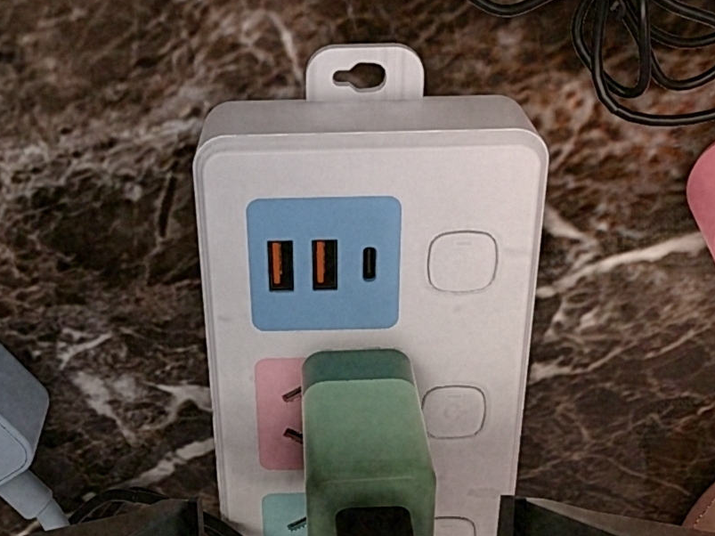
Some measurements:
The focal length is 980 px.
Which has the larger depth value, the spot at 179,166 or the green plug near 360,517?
the spot at 179,166

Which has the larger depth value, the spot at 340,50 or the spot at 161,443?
the spot at 161,443

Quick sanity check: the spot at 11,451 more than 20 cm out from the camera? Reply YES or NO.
YES

